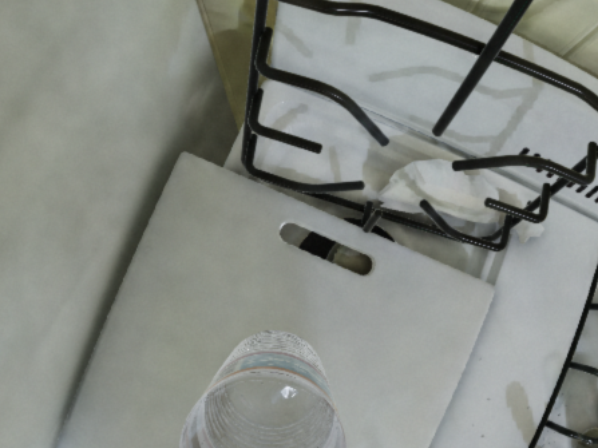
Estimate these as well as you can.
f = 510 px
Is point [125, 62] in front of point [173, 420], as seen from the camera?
yes
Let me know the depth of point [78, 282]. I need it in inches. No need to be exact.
13 inches
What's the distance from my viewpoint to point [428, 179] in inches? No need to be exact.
16 inches
